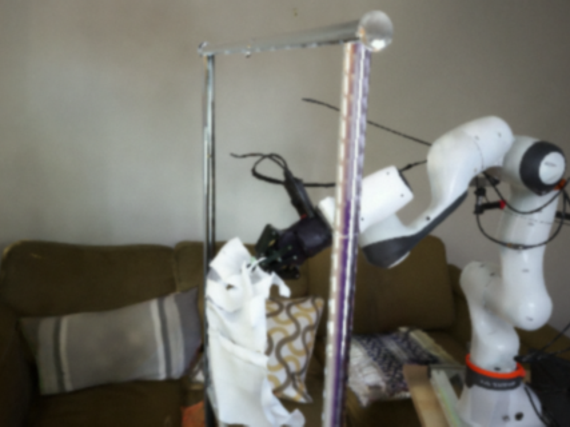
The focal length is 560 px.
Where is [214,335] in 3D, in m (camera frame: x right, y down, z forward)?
(-0.138, 0.237, 1.096)

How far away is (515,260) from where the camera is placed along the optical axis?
1.297m

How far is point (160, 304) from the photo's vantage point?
2.168 m

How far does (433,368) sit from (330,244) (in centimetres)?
81.8

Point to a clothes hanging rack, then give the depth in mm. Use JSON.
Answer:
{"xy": [355, 82], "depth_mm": 516}

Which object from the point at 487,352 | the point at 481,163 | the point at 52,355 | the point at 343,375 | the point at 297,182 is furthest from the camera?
the point at 52,355

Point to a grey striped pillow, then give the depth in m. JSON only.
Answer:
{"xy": [176, 328], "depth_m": 2.144}

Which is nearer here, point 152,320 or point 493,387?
point 493,387

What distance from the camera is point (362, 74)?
1.690 feet

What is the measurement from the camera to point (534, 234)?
1289mm

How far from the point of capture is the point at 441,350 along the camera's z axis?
214.9cm

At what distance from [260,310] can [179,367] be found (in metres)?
1.280

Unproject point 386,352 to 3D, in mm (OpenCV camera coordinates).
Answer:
(371, 511, 2073)

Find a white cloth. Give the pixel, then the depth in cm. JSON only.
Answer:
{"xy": [240, 360], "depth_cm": 102.3}

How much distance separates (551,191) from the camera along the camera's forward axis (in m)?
1.280

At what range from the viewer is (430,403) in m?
1.556

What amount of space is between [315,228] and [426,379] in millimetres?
872

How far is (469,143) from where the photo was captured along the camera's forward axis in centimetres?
116.7

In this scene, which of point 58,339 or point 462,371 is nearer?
point 462,371

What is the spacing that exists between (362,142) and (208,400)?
0.994 m
